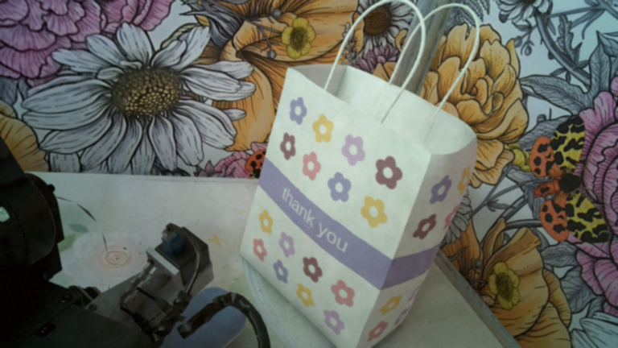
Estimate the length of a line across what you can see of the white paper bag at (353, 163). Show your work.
Physical size ~ 22.7 cm
Edges: (268, 141), (465, 193)
Apparent size = sqrt((465 - 268)**2 + (193 - 141)**2) = 204 px
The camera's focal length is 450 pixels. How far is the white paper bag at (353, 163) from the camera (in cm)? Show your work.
Depth = focal length * physical size / apparent size = 450 * 22.7 / 204 = 50.1 cm
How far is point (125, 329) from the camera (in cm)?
20.8
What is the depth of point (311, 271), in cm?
50.5
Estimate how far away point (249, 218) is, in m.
0.59
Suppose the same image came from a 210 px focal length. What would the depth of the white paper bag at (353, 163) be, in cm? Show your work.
Depth = focal length * physical size / apparent size = 210 * 22.7 / 204 = 23.4 cm
